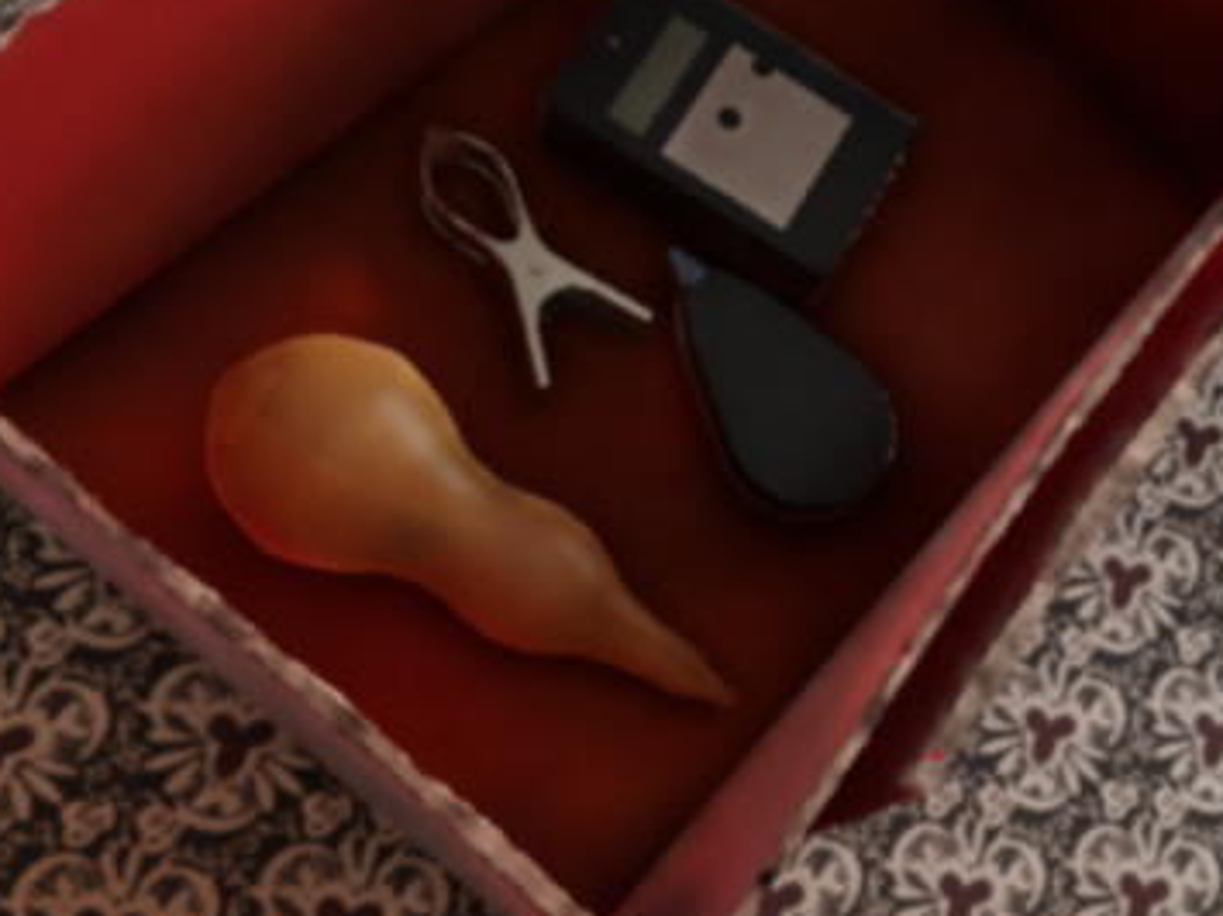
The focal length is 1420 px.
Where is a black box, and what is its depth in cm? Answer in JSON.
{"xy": [763, 125], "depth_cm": 36.3}
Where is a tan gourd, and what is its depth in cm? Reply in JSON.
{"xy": [353, 483], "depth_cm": 29.5}
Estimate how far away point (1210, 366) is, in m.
0.261
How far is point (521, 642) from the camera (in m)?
0.322
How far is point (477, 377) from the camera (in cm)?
35.5
